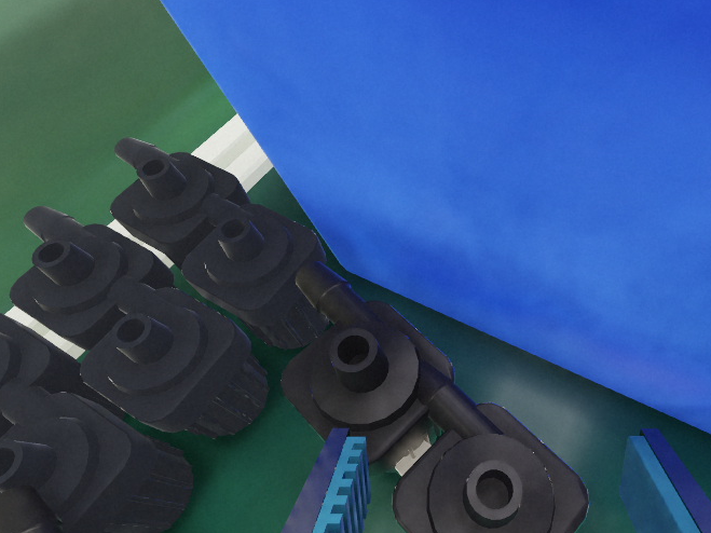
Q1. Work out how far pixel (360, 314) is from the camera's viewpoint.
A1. 13.9 centimeters

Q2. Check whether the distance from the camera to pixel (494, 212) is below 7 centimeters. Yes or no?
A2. no

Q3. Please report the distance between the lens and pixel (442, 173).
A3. 12.0 centimeters

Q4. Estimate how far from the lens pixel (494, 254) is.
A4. 13.8 centimeters

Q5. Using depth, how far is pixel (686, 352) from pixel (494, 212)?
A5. 7.4 centimeters

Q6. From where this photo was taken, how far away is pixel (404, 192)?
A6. 14.0 centimeters

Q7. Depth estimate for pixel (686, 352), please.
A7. 11.8 centimeters

